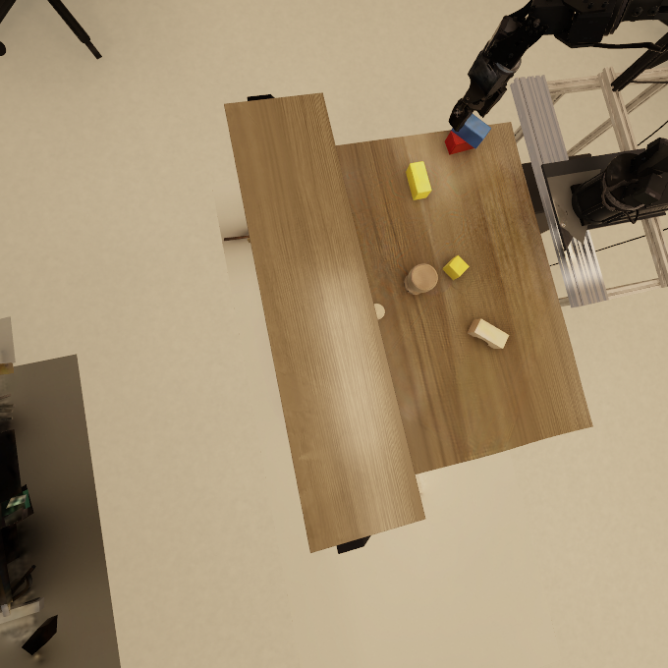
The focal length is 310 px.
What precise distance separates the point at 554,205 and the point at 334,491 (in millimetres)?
665

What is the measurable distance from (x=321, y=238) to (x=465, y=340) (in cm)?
33.6

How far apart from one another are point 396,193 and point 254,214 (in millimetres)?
296

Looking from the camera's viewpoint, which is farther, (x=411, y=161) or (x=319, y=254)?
(x=411, y=161)

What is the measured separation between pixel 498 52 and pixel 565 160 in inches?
13.64

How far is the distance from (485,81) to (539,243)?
321 mm

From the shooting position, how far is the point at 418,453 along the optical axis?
563 millimetres

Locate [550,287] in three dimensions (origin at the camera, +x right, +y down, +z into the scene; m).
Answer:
(0.432, -0.093, 0.589)

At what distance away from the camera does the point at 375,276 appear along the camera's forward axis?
573mm

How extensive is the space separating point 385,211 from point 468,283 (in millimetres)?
212

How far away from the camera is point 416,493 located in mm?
430

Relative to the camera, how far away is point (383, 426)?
1.416ft

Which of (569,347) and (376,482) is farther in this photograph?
(569,347)

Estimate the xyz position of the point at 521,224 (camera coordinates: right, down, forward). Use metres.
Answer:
(0.378, -0.222, 0.592)

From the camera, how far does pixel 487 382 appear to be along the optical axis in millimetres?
575

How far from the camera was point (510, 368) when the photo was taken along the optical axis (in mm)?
578

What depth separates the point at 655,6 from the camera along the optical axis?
282mm

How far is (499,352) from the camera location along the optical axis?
0.58m

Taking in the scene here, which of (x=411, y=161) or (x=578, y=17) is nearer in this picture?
(x=578, y=17)

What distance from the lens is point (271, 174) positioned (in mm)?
439

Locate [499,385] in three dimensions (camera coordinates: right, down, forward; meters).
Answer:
(0.313, 0.097, 0.576)
